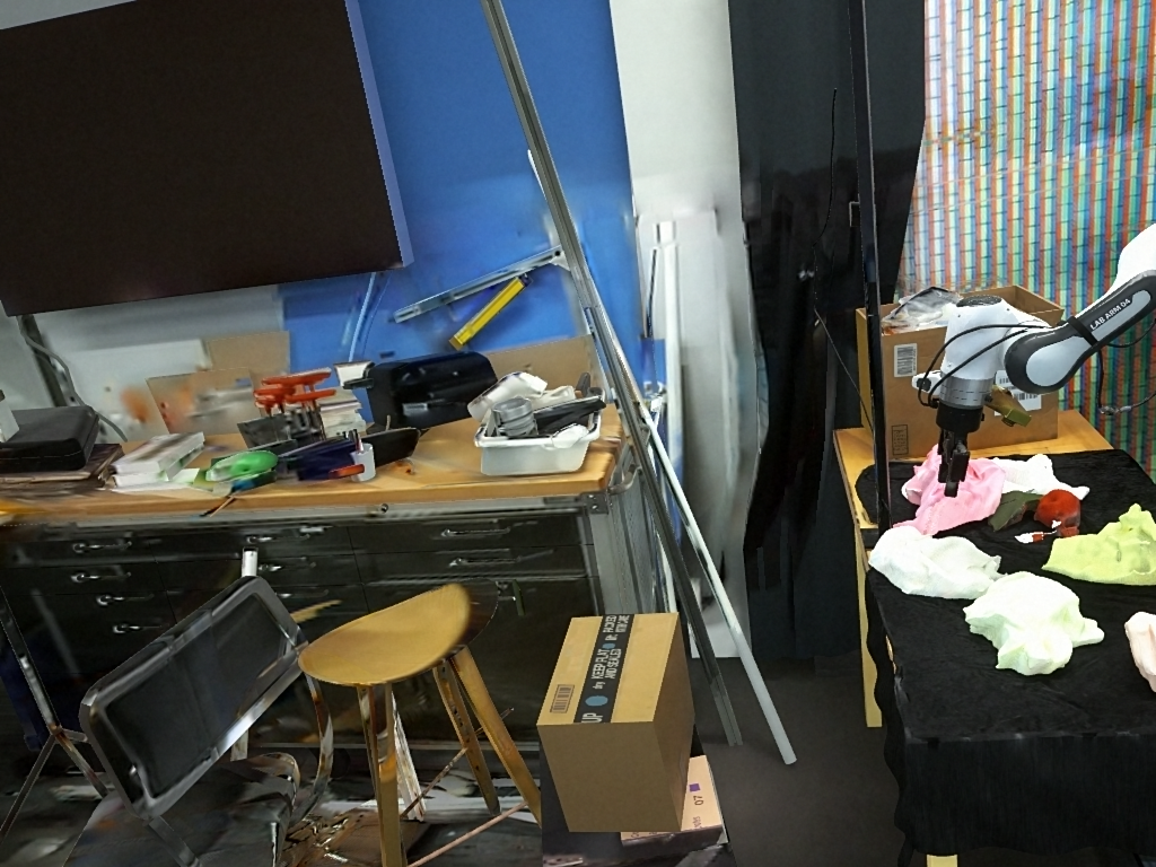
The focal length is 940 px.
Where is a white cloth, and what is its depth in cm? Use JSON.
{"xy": [901, 560], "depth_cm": 170.1}
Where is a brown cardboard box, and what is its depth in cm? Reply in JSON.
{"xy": [630, 701], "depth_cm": 164.4}
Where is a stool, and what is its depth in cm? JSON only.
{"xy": [362, 665], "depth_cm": 194.1}
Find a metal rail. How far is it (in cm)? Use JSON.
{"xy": [639, 447], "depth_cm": 231.7}
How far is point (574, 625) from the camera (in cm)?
190.3
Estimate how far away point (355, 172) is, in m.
2.686
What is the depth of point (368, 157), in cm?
266.1
